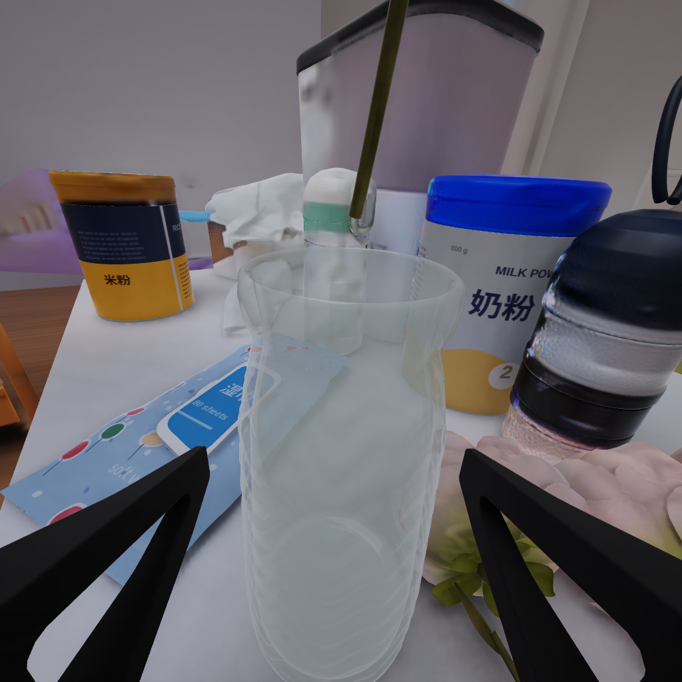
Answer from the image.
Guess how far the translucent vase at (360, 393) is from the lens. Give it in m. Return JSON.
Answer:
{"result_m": 0.065}
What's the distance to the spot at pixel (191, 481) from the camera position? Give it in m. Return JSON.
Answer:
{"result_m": 0.095}
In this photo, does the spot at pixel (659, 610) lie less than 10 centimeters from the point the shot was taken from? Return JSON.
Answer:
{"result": true}
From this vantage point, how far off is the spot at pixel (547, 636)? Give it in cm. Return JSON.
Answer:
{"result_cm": 7.4}
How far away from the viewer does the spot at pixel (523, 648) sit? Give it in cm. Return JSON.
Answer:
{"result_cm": 7.4}
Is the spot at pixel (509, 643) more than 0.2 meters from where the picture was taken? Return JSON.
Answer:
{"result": false}
